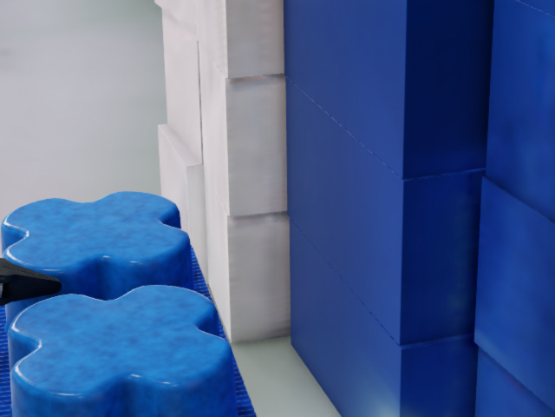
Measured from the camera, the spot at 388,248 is 112.8 centimetres away.
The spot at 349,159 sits 119.0 centimetres from the camera.
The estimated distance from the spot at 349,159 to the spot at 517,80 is 22.2 centimetres.
